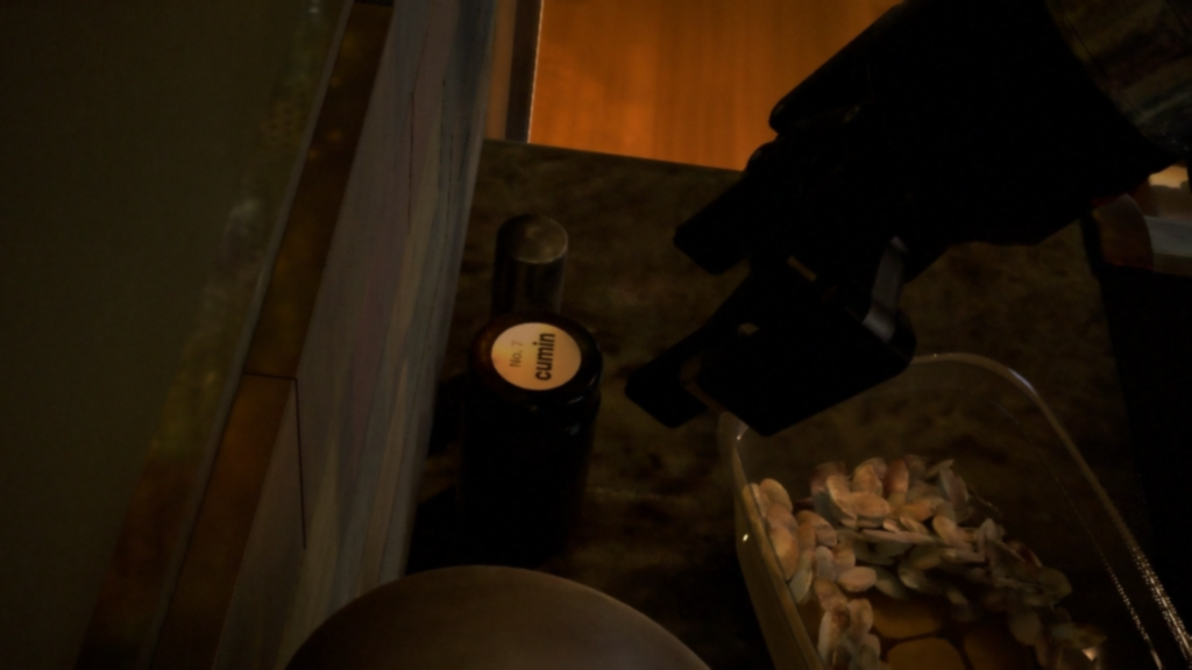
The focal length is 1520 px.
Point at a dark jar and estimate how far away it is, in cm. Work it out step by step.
Position in the image: (537, 478)
Edges: (458, 462), (588, 476)
Apparent size = √((588 − 458)² + (476 − 462)²) = 131 px
Physical size ≈ 4.7 cm
Depth = focal length × physical size ÷ apparent size = 1520 × 4.7 ÷ 131 = 54.5 cm
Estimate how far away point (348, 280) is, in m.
0.296
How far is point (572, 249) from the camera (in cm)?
68.6
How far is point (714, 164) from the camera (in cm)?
215.1
